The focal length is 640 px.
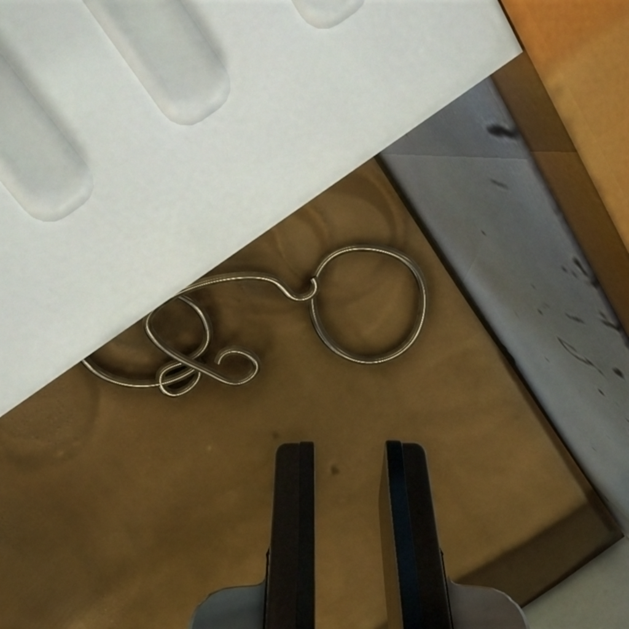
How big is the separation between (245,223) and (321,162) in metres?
0.01

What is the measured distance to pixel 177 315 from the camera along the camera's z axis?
17.5 centimetres

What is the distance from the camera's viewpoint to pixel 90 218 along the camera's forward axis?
0.234ft

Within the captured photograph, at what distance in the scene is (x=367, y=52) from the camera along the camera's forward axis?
7.2 centimetres

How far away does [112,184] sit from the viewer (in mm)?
71

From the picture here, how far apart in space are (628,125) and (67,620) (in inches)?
7.55

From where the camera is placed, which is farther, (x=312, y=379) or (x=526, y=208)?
(x=312, y=379)

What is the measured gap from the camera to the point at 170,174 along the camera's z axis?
7.2 centimetres

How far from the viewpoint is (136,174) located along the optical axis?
71mm

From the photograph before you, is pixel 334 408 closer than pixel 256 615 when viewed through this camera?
No

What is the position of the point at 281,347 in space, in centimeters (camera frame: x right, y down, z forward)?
(-0.9, 0.9, 18.1)

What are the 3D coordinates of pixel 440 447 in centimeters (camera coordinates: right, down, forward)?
(3.6, 3.8, 18.2)

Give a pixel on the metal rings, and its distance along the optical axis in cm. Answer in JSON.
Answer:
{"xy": [409, 264], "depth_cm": 17.1}

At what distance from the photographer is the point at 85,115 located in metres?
0.07

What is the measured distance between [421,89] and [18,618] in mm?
188

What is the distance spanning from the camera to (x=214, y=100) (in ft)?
0.23

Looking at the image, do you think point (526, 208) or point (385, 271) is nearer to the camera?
point (526, 208)

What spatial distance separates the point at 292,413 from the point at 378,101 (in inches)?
4.86
